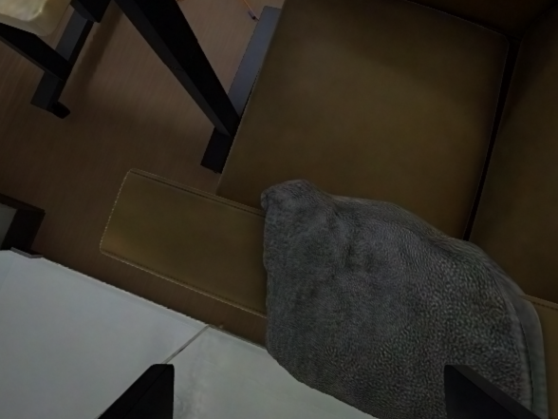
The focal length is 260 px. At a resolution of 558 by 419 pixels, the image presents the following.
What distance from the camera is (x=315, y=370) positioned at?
0.22 m

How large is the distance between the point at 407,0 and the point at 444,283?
0.65m

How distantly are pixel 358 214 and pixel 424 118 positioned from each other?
14.66 inches

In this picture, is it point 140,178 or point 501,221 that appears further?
point 501,221

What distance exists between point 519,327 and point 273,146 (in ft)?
1.41

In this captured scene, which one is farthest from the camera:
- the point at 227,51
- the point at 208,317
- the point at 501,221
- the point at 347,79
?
the point at 227,51

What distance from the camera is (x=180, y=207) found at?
0.919 feet

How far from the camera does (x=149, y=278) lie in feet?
3.28

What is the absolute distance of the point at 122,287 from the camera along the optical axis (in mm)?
1006

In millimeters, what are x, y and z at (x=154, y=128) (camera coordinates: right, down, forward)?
(-512, -330, 1082)

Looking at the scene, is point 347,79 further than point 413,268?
Yes

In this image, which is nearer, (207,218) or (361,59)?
(207,218)

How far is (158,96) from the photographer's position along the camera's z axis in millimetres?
1100

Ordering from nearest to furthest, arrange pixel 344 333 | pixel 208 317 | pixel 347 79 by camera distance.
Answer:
pixel 344 333 → pixel 347 79 → pixel 208 317

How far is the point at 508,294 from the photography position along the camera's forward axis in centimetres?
23.1

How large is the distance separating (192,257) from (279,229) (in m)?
0.11

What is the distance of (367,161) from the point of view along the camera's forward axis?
1.599 ft

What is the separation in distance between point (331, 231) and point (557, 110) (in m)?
0.42

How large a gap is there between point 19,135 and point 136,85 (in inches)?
21.57

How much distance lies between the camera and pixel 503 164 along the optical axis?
454 mm

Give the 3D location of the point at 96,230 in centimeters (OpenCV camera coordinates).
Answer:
(-72.8, 8.5, 104.9)

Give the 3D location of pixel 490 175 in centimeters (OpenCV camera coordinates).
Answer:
(41.2, -6.6, 49.0)

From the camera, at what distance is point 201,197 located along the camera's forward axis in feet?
0.92
